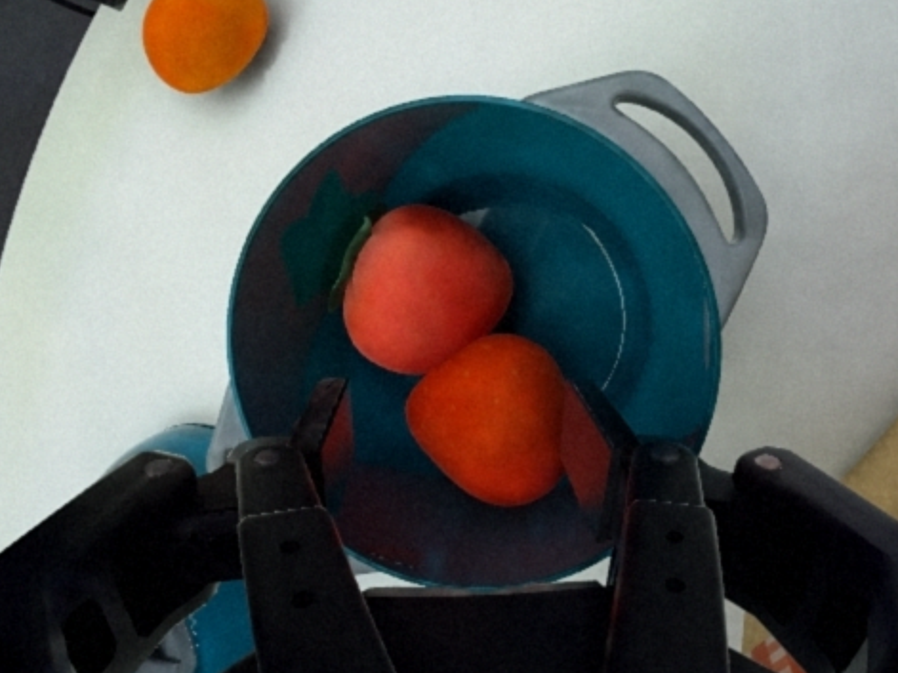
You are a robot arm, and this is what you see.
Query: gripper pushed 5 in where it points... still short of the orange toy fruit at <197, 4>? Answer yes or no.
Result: no
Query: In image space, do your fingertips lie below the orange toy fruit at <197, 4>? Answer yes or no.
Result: yes
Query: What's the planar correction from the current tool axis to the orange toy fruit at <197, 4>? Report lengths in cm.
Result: left: 9.4 cm; up: 12.7 cm
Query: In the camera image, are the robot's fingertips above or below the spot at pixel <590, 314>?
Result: below
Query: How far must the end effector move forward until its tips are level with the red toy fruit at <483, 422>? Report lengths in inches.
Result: ~0.3 in
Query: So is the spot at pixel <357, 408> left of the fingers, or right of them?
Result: left
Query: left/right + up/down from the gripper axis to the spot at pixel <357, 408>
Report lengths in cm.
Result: left: 3.1 cm; down: 1.9 cm
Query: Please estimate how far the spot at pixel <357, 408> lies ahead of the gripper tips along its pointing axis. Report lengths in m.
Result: ~0.043 m
